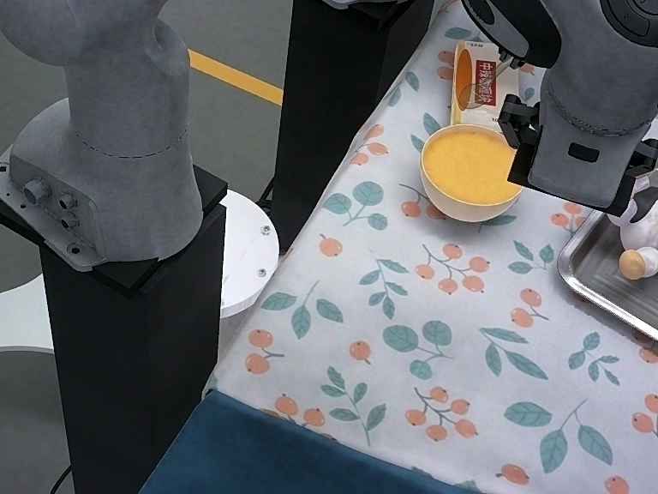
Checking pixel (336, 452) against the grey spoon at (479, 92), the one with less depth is pixel (336, 452).
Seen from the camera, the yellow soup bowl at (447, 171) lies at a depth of 47.6 in.
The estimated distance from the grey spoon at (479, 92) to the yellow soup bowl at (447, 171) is 5.2 in.
